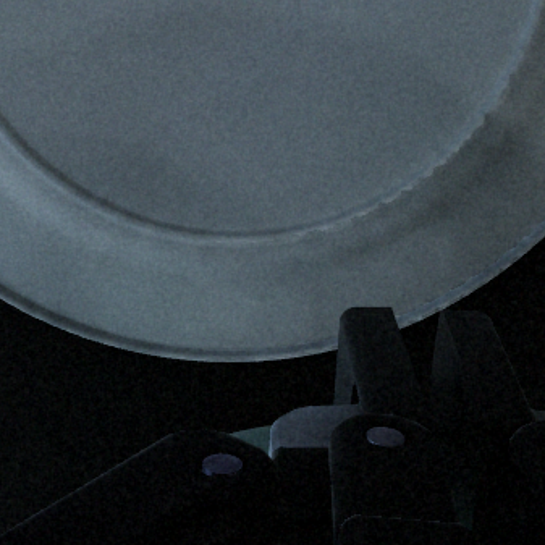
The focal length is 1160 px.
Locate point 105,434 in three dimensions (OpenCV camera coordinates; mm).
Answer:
(-40, 39, 282)

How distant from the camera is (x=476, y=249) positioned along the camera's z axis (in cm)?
26.8

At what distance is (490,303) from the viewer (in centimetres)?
27.7

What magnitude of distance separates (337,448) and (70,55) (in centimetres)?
13.8

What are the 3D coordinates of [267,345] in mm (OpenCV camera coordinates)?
(-1, 17, 274)

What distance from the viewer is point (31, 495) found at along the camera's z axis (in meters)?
0.287

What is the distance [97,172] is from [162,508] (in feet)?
0.470

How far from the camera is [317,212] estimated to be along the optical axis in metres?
0.253

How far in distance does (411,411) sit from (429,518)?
0.028 m

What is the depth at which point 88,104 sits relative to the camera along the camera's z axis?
0.242 meters

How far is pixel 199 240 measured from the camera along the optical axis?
0.253 m

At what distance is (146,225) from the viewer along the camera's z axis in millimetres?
251

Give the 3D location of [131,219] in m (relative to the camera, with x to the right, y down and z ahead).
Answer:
(-0.030, -0.011, 0.250)

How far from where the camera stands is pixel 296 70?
0.242 meters

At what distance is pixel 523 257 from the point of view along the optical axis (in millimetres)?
274

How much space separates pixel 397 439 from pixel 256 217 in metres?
0.131

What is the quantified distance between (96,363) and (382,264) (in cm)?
7.1

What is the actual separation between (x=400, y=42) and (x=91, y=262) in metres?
0.083
